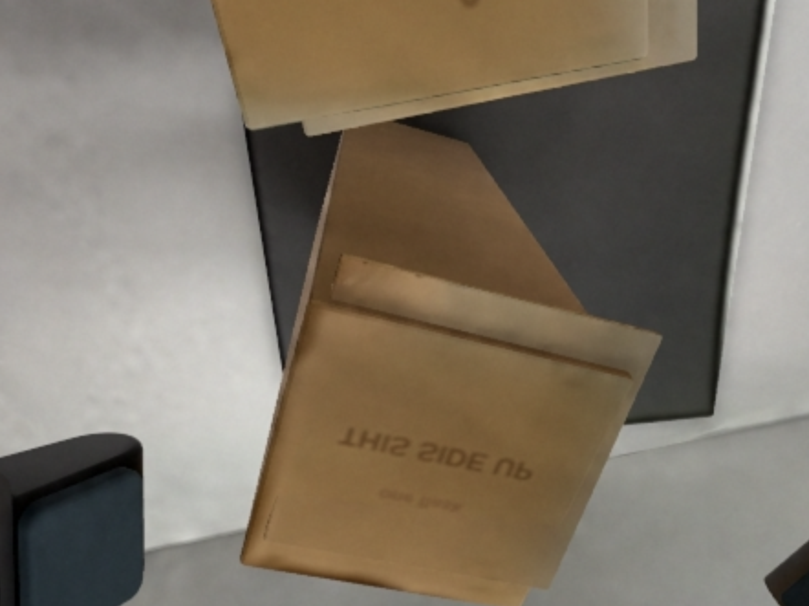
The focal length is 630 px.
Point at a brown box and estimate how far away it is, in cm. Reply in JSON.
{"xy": [482, 434], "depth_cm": 12.0}
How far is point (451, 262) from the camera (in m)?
0.15
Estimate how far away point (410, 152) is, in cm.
25.0
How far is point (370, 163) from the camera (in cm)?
21.2
